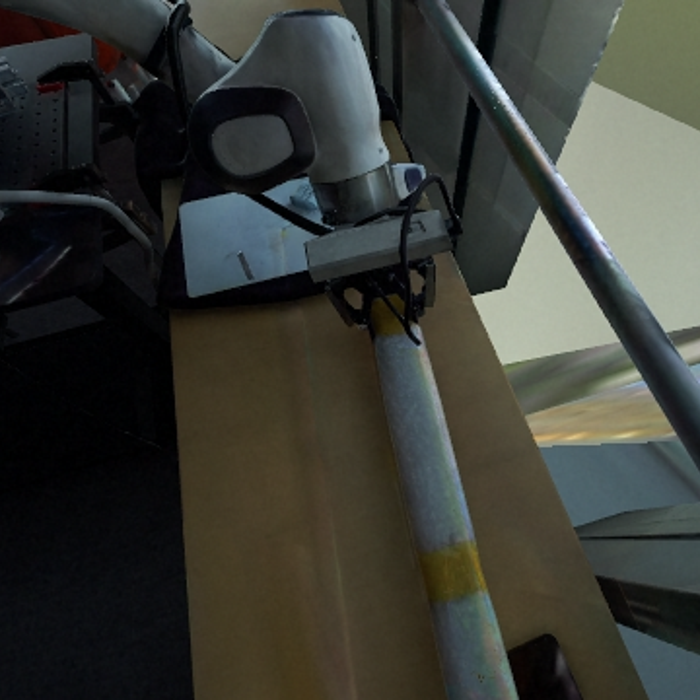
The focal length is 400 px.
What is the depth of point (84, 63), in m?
0.653
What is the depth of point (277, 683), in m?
0.430
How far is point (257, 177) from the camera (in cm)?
36.6
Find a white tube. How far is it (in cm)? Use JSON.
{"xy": [419, 397], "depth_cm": 49.2}
